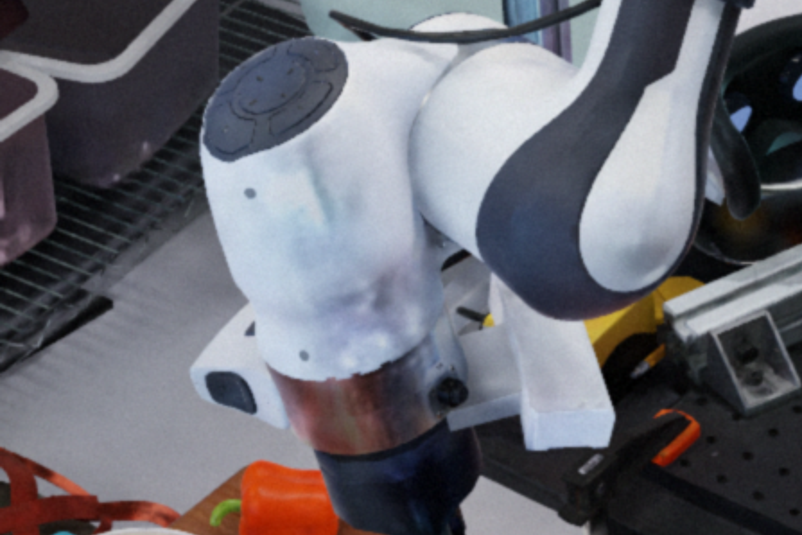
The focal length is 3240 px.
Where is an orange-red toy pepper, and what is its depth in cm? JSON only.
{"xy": [295, 494], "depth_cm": 179.7}
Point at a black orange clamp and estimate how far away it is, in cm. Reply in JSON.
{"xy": [596, 473], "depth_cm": 179.3}
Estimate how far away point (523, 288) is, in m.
1.388
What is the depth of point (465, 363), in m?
1.490
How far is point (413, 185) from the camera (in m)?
1.441
